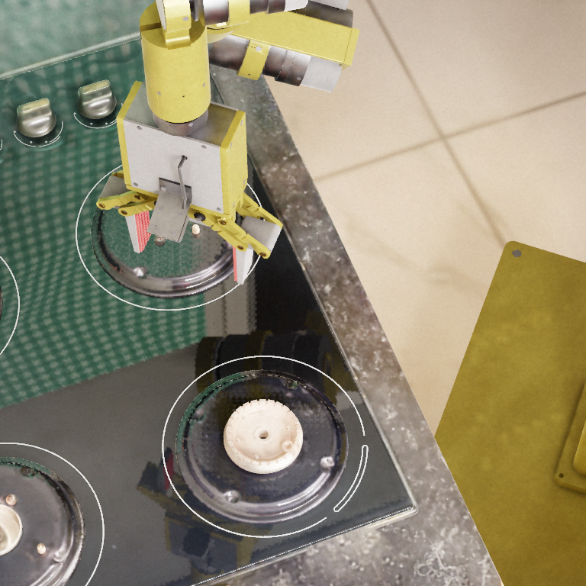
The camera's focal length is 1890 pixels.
### Which object, the point at (x=565, y=275) or the point at (x=289, y=214), has more distance to the camera? Format: JSON
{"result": "point at (x=565, y=275)"}

### Which object, the hob knob at pixel (x=36, y=120) or the point at (x=497, y=393), has more distance to the camera? Format: JSON
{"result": "point at (x=497, y=393)"}

### Which object, the point at (x=514, y=392) or the point at (x=214, y=91), has more distance to the camera? Format: JSON
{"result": "point at (x=514, y=392)"}

### Calculate the distance from the point at (x=565, y=275) to the hob knob at pixel (x=36, y=120). Answer in feet. Format: JSON
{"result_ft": 3.0}

### Depth of the point at (x=347, y=515) from the viewer (feet)? Format: JSON
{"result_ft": 5.6}

### Need depth of the point at (x=273, y=126) from the camera. Answer in feet. Format: JSON
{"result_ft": 6.4}

